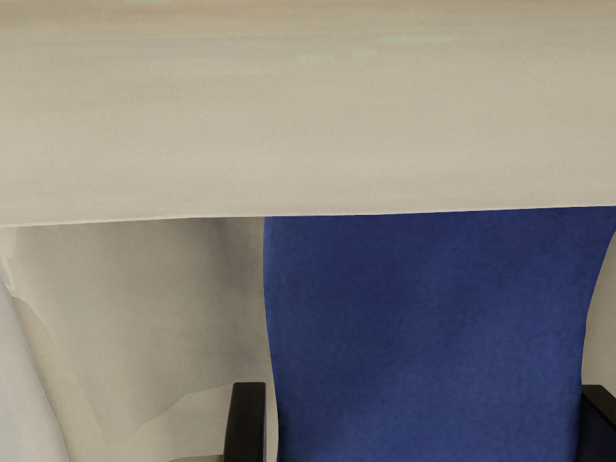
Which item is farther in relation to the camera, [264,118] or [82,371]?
[82,371]

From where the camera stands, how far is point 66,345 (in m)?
0.18

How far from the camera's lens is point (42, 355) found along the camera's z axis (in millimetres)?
180

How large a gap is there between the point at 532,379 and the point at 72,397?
109 mm

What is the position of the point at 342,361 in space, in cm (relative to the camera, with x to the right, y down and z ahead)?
(0.7, 2.5, 14.6)

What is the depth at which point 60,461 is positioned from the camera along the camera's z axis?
19.9cm

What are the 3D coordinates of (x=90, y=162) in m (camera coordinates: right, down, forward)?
(-0.014, -0.004, 0.050)

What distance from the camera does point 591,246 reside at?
0.478ft

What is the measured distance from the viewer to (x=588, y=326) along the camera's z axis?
18.5 cm

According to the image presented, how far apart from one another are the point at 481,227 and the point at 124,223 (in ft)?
0.24

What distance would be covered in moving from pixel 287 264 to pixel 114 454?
9.2 centimetres

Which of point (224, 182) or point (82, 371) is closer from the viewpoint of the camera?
point (224, 182)

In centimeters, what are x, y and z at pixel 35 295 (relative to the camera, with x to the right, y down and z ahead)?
(-6.0, 1.4, 17.0)

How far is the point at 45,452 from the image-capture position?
0.622ft

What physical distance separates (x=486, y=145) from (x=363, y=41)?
1.1 centimetres

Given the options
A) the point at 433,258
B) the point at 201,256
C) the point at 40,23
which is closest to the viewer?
the point at 40,23

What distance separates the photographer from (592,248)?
0.15 metres

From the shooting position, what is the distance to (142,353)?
0.18 m

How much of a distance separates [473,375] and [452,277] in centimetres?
2.1

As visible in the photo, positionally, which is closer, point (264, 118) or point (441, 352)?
point (264, 118)

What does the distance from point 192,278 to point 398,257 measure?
0.05 metres

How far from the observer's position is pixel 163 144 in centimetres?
5.0

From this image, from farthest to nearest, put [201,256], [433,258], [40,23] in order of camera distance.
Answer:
[201,256] → [433,258] → [40,23]
